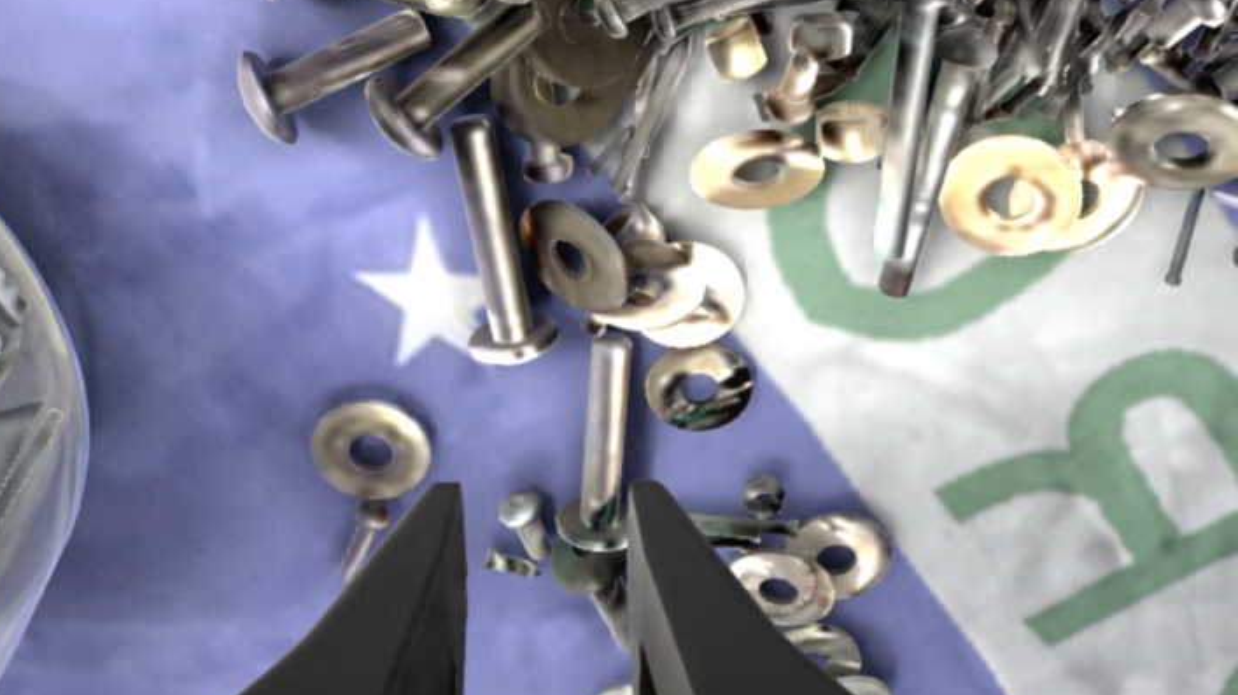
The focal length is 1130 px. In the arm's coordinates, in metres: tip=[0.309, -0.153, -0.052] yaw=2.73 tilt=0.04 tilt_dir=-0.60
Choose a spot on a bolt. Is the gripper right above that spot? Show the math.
Bolt: pixel (610, 370)
Where the gripper would land: (560, 288)
Offset right in the image ≈ 0.007 m
Offset up in the image ≈ -0.009 m
Image right, in the arm's axes = (cos(yaw), sin(yaw)) = (cos(2.73), sin(2.73)) = (-0.916, 0.400)
Image up, in the arm's axes = (-sin(yaw), cos(yaw)) = (-0.400, -0.916)
Move = offset right * image right + offset up * image up = 0.007 * (-0.916, 0.400) + (-0.009) * (-0.400, -0.916) = (-0.003, 0.011) m
Target = tip + move = (0.309, -0.153) + (-0.003, 0.011) = (0.306, -0.142) m
Length of the move = sqrt((-0.003)^2 + 0.011^2) = 0.011 m
Lined up (within 0.02 m)? 0.011 < 0.02, so yes
